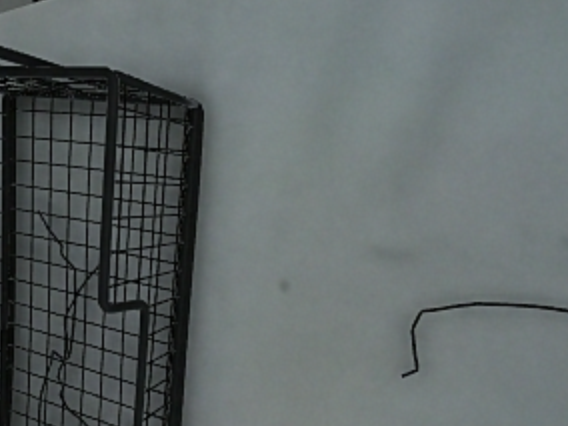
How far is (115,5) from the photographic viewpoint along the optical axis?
234mm

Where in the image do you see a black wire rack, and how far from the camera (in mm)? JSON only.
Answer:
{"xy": [105, 85], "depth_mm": 190}

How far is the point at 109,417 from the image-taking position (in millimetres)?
241

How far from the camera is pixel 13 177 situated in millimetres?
255

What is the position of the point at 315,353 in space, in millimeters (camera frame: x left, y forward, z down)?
(-12, 200, 60)

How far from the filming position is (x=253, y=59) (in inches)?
8.22

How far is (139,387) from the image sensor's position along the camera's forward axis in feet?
0.625

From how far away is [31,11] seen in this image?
0.830ft

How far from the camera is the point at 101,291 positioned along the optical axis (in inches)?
6.58

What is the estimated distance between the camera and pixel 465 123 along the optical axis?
0.179 meters
